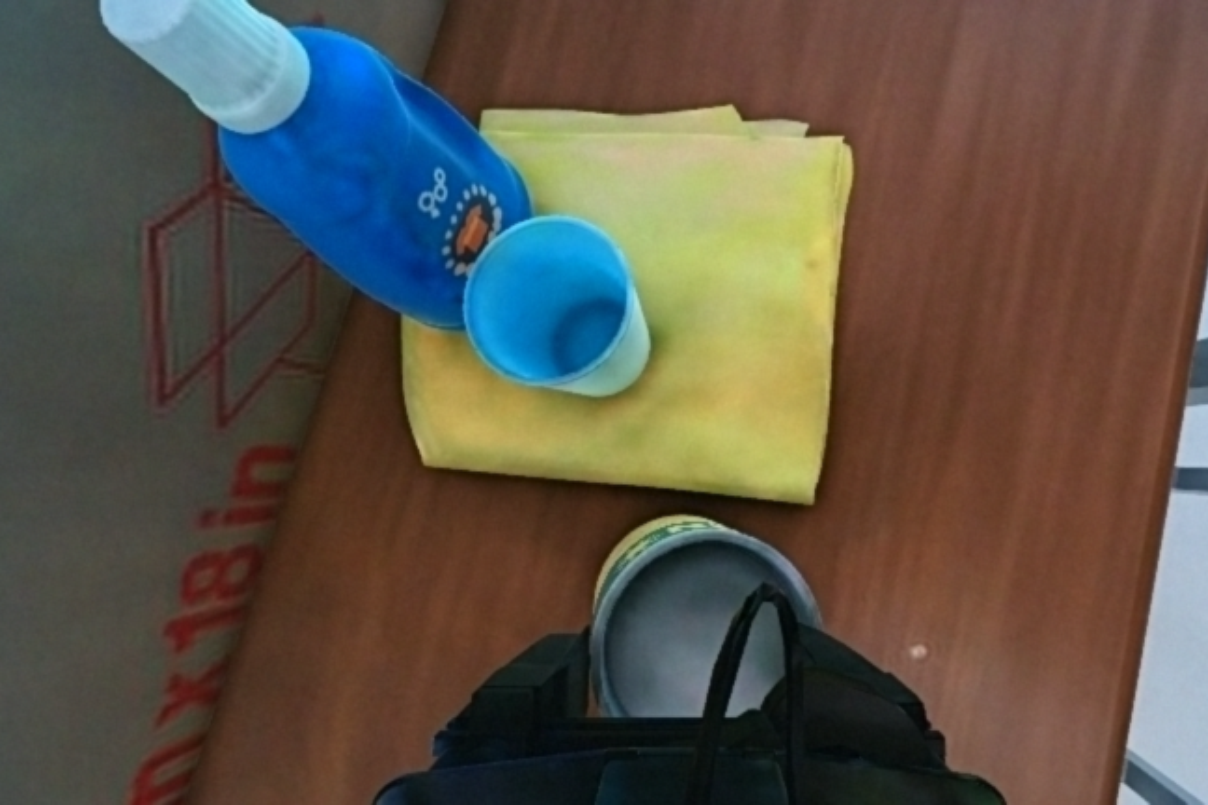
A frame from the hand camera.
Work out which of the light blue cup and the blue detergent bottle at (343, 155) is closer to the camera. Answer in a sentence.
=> The blue detergent bottle is closest.
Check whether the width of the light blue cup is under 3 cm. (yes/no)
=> No
